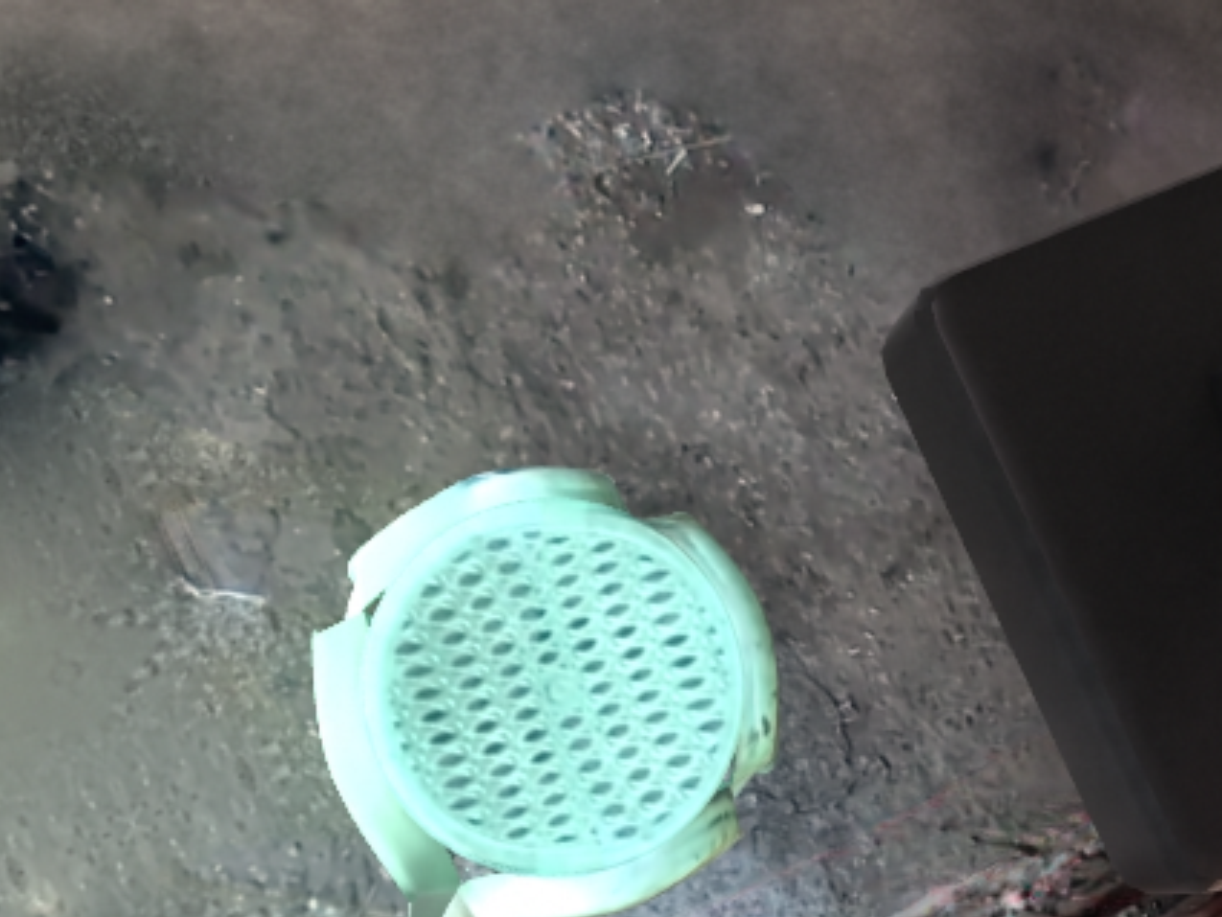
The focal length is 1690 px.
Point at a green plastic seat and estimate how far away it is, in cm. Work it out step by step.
Location: (498, 702)
Edges: (325, 749), (772, 637)
Apparent size = √((772 − 325)² + (749 − 637)²) = 461 px
Actual size ≈ 32.7 cm
Depth = focal length × actual size ÷ apparent size = 1690 × 32.7 ÷ 461 = 119.9 cm
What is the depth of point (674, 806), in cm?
119.5
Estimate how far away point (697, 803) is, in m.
1.198
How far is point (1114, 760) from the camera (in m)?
1.481
